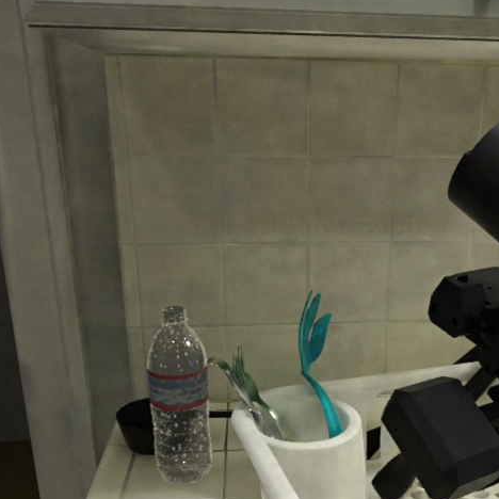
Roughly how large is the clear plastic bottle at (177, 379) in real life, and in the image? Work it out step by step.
Physical size ≈ 19.4 cm
Opposite edges: (173, 306), (184, 483)
Apparent size = √((184 - 173)² + (483 - 306)²) = 177 px
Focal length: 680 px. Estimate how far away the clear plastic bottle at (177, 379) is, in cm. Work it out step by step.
Depth = focal length · physical size / apparent size = 680 · 19.4 / 177 = 74.5 cm
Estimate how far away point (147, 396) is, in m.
0.930
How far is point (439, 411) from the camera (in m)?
0.347
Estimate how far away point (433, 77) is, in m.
0.831
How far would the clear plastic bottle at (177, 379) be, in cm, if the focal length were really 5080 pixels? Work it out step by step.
Depth = focal length · physical size / apparent size = 5080 · 19.4 / 177 = 556.8 cm
